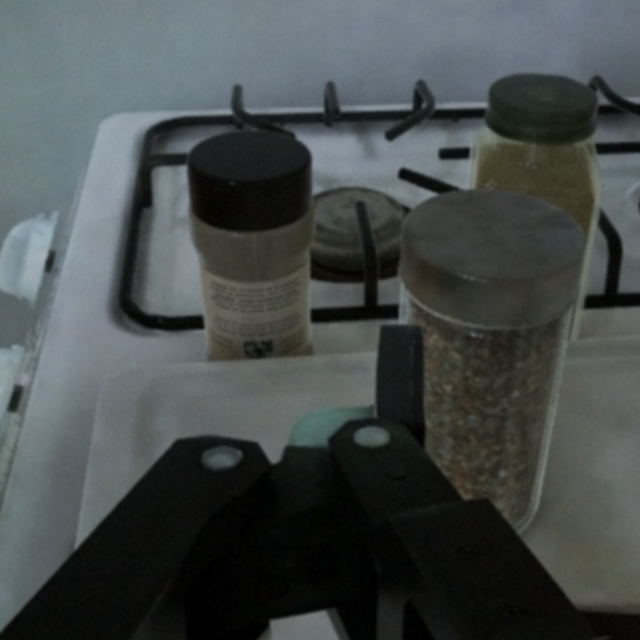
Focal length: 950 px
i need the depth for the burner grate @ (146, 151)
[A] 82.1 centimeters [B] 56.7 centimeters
B
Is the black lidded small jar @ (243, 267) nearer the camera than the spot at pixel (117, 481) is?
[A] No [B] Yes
A
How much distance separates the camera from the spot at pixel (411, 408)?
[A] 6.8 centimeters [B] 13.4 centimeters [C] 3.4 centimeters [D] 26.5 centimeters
B
